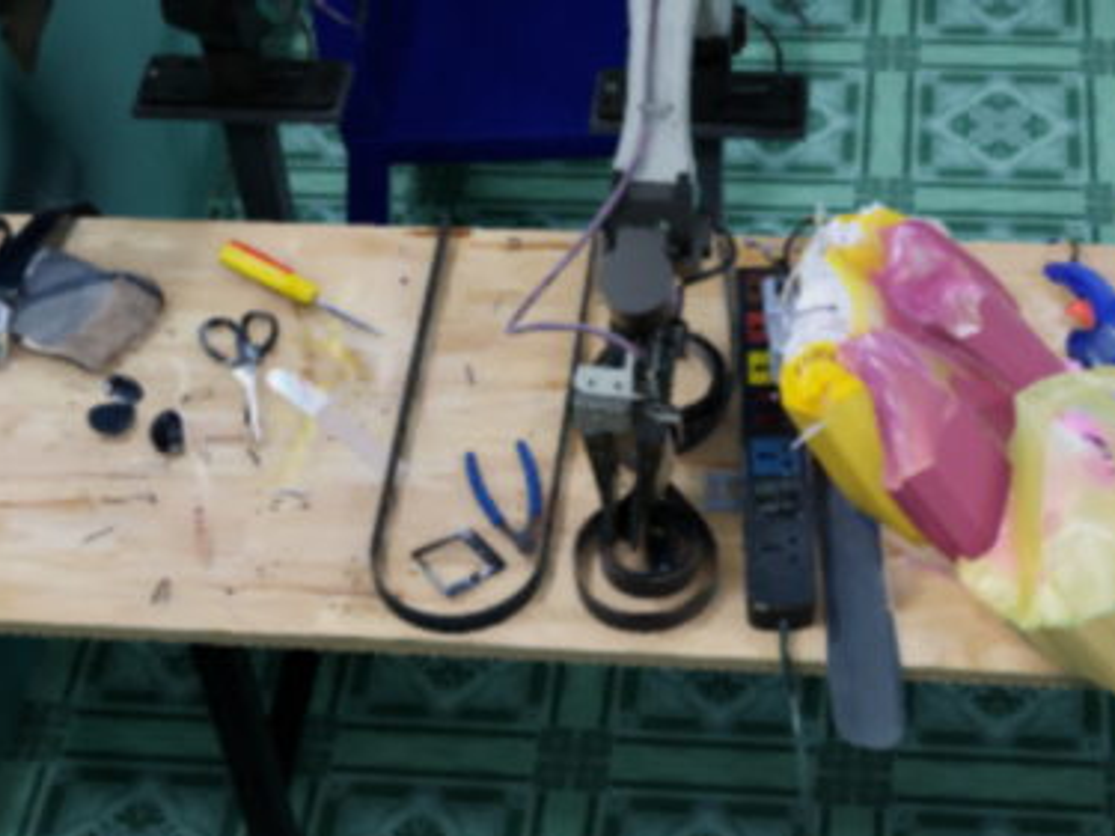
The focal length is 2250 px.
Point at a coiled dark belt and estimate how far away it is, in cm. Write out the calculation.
Position in the image: (679, 510)
Endpoints: (577, 591), (716, 539)
Size in pixels = √((716 − 577)² + (591 − 539)²) = 148 px
True size ≈ 12.6 cm
Depth = focal length × true size / size in pixels = 2250 × 12.6 / 148 = 191.6 cm
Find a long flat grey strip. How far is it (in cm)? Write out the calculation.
Position in the image: (875, 661)
Endpoints: (823, 603), (888, 598)
Size in pixels = √((888 − 823)² + (603 − 598)²) = 65 px
True size ≈ 5.2 cm
Depth = focal length × true size / size in pixels = 2250 × 5.2 / 65 = 180.0 cm
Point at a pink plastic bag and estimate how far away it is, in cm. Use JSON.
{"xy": [964, 367], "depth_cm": 186.2}
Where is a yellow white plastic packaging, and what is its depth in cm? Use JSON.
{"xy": [828, 296], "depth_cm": 186.8}
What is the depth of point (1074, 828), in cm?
227.7
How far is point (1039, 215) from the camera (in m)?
2.874
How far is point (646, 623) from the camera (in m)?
1.780
